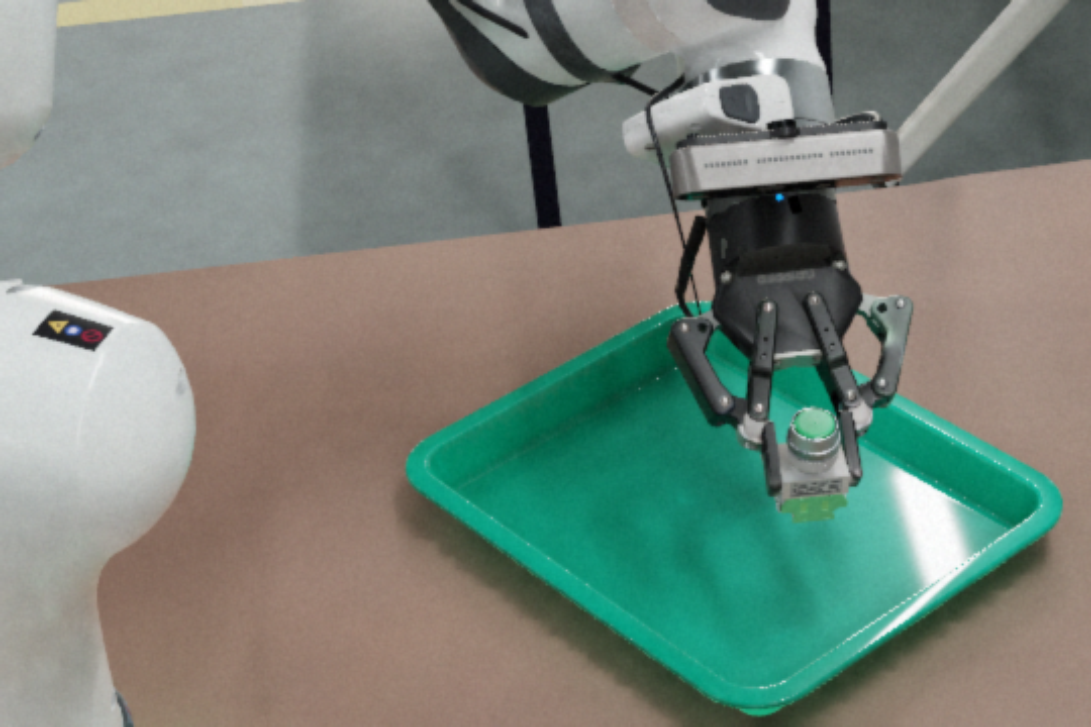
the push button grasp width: 0.04m
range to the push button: 1.30m
